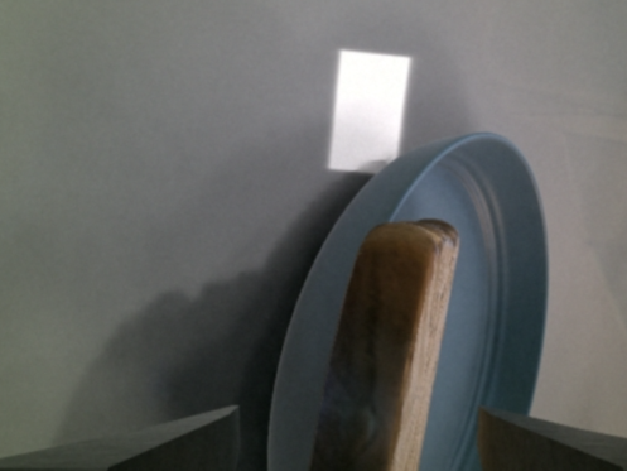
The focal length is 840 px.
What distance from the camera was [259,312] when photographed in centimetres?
28.3

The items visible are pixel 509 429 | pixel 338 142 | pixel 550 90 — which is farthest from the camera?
pixel 550 90

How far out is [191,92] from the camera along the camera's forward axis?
239mm

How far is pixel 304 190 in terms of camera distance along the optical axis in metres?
0.293

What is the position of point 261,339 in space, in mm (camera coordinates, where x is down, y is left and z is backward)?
(35, 18, -286)

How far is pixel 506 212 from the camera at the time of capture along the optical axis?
15.86 inches

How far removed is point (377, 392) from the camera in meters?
0.202

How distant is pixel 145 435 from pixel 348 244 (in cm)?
13.9

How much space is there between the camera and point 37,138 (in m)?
0.200

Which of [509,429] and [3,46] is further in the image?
[3,46]

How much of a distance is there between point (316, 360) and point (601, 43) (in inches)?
14.93

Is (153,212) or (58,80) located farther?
(153,212)

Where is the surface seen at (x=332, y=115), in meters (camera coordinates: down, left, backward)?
(-0.043, -0.007, -0.300)

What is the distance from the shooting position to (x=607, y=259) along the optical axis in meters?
0.649

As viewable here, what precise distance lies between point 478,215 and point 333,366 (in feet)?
0.699

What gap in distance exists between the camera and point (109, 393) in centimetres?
23.2

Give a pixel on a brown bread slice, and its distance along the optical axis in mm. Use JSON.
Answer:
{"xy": [395, 259], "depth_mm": 215}

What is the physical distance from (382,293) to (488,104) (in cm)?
22.9
